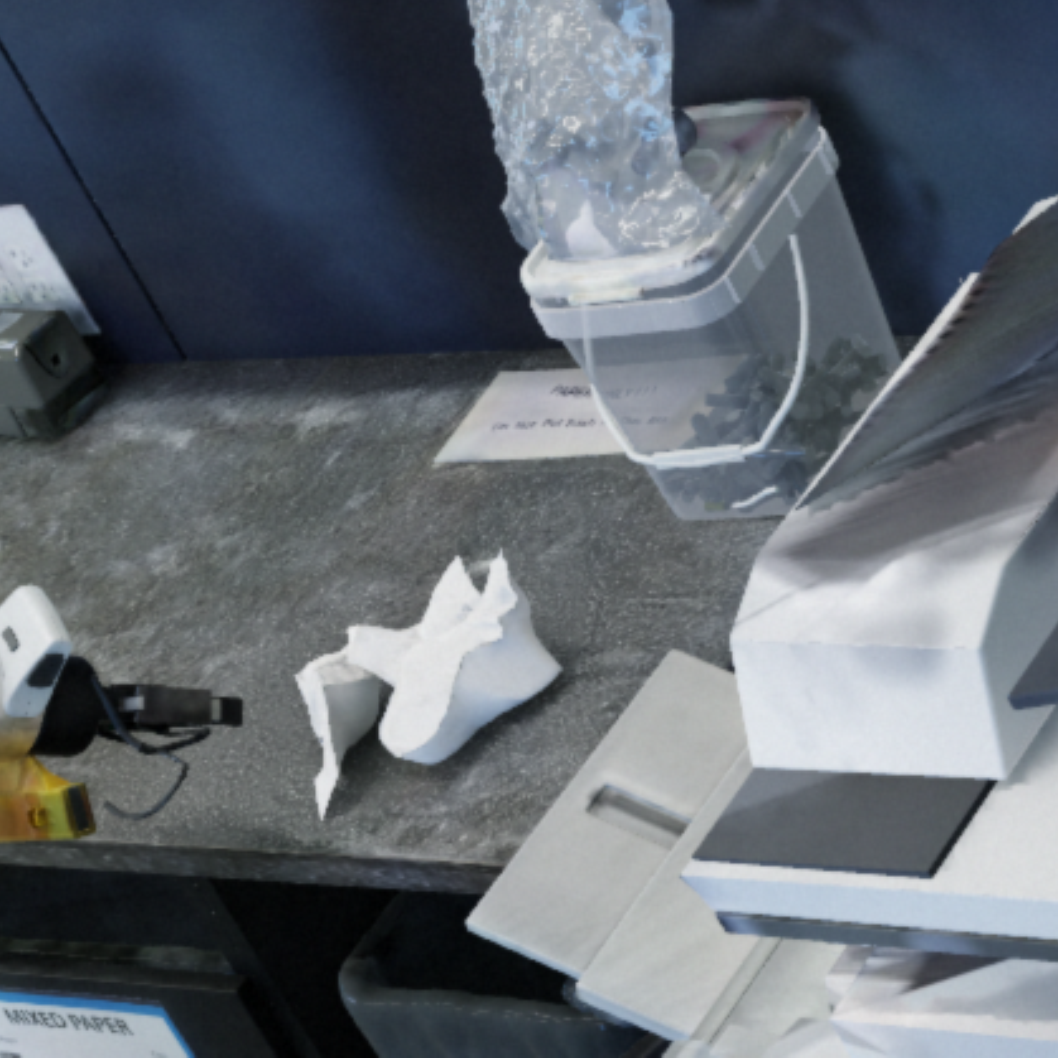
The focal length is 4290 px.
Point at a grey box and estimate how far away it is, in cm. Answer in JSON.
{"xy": [31, 372], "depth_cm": 396.0}
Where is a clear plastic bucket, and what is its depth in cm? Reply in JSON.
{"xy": [791, 342], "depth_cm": 332.5}
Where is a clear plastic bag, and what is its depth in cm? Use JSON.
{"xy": [587, 200], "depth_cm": 328.9}
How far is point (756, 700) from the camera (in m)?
2.715
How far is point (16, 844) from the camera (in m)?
3.457
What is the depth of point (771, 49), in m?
3.378
